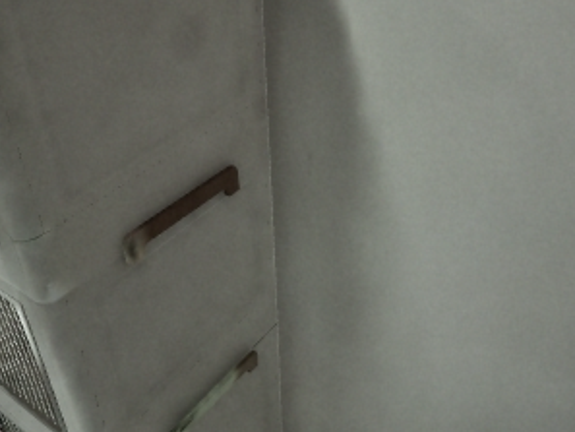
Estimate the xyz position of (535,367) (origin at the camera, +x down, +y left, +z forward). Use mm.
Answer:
(149, -243, 649)

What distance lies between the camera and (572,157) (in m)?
0.518

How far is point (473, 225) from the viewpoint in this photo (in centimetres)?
60.9

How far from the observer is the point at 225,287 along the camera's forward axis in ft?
2.324

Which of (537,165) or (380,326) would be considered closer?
(537,165)

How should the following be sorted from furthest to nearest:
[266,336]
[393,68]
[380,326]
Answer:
1. [266,336]
2. [380,326]
3. [393,68]

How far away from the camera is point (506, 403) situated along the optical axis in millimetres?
699

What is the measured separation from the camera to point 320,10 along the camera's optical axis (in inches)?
23.24

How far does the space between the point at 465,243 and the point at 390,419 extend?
1.055 feet

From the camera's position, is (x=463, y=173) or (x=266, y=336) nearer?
(x=463, y=173)

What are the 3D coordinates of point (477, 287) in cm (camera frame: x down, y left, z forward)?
(7.0, -18.6, 64.3)

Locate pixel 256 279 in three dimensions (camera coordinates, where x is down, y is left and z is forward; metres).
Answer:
(0.075, 0.037, 0.760)

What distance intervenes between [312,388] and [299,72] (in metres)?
0.473

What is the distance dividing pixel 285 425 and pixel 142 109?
26.06 inches

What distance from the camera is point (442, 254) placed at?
64.9cm

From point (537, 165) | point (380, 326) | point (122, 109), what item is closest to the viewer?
point (122, 109)

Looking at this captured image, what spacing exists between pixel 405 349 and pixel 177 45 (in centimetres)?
43.8

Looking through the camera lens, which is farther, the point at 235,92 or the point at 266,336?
the point at 266,336

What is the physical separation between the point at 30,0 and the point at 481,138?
0.371m

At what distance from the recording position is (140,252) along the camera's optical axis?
0.554 m

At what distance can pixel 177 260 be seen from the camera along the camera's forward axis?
618 mm

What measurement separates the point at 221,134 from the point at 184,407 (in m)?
0.316

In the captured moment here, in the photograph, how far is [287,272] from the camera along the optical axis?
81.7 cm
